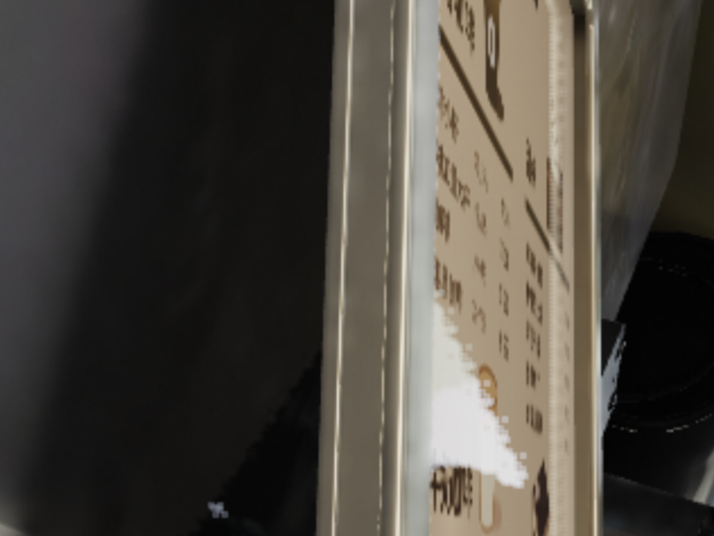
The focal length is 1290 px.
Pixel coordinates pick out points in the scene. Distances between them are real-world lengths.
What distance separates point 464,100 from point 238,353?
5.7 centimetres

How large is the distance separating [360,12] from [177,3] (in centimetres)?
4.2

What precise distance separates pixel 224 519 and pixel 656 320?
1.795 feet

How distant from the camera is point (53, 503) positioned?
0.544ft

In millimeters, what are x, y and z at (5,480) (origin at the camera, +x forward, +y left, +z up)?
(154, 41, -25)

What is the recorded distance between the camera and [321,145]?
0.719ft

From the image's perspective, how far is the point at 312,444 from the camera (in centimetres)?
25.6

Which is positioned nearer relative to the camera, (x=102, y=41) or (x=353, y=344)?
(x=353, y=344)

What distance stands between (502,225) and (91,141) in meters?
0.084

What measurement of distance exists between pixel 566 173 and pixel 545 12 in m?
0.048

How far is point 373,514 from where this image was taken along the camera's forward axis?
0.116 m

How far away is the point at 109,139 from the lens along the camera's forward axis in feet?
0.511

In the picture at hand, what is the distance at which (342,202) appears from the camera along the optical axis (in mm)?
123

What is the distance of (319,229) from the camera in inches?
8.99

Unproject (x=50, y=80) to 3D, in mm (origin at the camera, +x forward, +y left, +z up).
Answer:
(142, 33, 20)

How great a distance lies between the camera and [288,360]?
23.1 centimetres

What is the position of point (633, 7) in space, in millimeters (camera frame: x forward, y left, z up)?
(466, -101, 95)

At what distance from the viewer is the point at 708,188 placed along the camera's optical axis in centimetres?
73.8
